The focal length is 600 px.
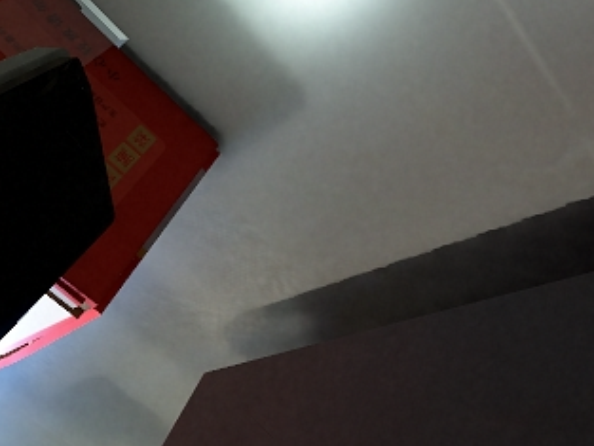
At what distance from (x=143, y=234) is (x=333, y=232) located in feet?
0.40

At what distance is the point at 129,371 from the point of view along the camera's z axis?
0.66m

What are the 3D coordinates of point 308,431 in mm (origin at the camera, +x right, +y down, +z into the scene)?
(9, 107, 329)

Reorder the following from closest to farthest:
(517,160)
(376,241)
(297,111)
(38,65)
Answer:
(38,65)
(517,160)
(297,111)
(376,241)

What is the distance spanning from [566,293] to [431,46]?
0.13 meters

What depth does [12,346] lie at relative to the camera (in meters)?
0.34

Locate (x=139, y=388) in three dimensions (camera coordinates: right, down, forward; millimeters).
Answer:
(-152, 165, 681)

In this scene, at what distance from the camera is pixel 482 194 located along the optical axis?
1.053 feet

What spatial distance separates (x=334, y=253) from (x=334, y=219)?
33mm

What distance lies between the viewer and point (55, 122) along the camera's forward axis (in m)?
0.08

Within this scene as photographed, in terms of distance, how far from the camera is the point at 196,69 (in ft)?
1.12

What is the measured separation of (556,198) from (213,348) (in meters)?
0.35

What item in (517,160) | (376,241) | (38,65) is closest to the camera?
(38,65)

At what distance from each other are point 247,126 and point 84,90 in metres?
0.28

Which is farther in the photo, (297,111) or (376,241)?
(376,241)

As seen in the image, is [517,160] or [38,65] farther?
[517,160]

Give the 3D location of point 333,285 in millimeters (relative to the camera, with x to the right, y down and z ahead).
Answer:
(28, 43, 433)

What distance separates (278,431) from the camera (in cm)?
34.9

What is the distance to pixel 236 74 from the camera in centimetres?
33.2

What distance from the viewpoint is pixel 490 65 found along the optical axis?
264 mm

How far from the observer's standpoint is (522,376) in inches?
9.68

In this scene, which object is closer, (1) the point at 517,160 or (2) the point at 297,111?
(1) the point at 517,160

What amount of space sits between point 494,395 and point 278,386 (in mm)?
162
